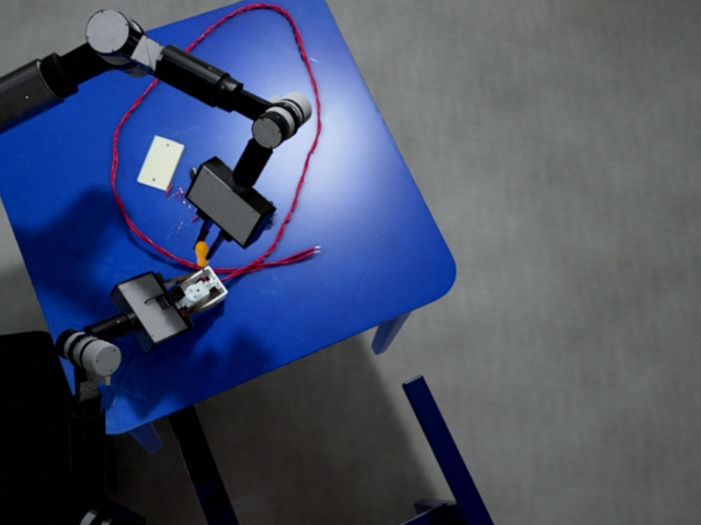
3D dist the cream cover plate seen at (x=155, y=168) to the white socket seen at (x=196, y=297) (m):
0.3
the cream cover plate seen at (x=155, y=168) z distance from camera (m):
1.8
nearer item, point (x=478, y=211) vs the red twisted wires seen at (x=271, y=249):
red twisted wires seen at (x=271, y=249)
